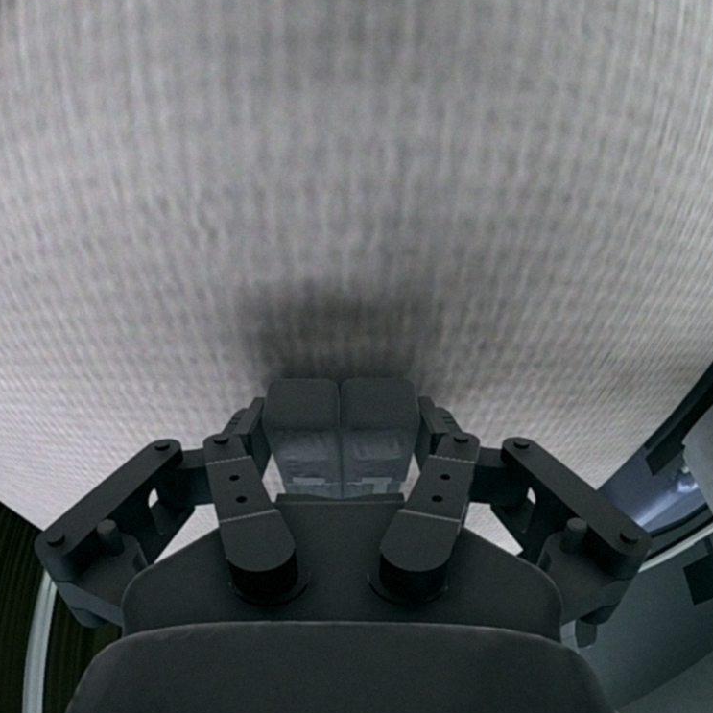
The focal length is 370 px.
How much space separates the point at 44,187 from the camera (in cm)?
8.4

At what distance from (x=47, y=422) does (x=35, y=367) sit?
58 millimetres

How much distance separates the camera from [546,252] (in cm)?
11.6

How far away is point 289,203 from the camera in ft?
0.33

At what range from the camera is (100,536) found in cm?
6.3

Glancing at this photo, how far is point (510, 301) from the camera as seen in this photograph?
0.431 ft

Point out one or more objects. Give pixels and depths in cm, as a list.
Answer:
- dark grey folded stand [314, 448]: 14.0 cm

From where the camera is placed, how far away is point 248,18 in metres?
0.06

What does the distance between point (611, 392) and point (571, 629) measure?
1.777 ft

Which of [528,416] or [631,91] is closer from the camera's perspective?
[631,91]

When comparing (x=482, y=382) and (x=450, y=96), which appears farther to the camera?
(x=482, y=382)

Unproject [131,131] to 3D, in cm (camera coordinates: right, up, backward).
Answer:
(-6.4, 6.4, -7.9)

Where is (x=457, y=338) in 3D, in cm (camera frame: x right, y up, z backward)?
(4.0, 0.7, -14.4)

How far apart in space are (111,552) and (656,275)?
0.21 meters

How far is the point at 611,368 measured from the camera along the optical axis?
0.16 metres

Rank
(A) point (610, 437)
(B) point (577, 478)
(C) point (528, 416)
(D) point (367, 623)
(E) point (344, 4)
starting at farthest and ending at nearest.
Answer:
(A) point (610, 437) > (C) point (528, 416) > (B) point (577, 478) > (E) point (344, 4) > (D) point (367, 623)

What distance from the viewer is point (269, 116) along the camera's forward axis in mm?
83

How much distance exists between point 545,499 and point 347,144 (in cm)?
10.7
